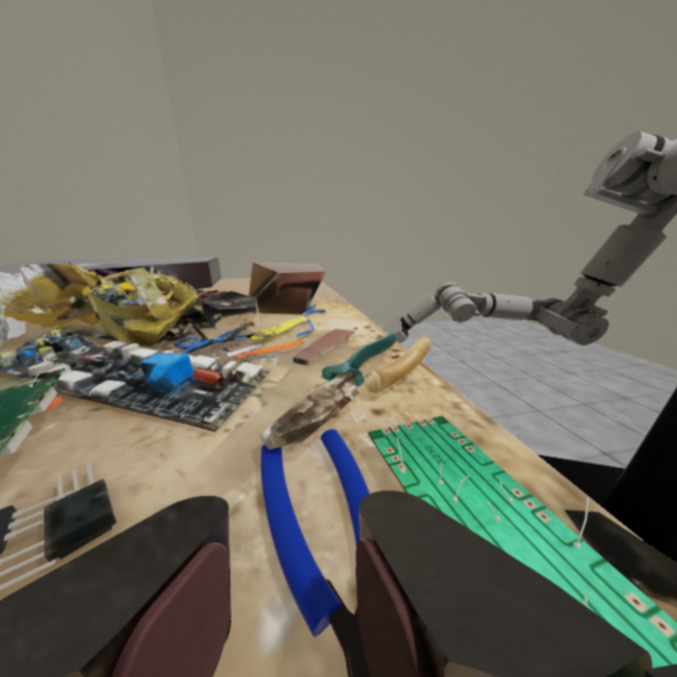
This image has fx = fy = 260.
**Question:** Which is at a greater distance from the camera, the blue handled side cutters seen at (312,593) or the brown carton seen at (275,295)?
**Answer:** brown carton

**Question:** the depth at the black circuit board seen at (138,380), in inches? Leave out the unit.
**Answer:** 7.9

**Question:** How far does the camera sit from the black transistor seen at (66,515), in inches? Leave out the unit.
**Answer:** 3.7

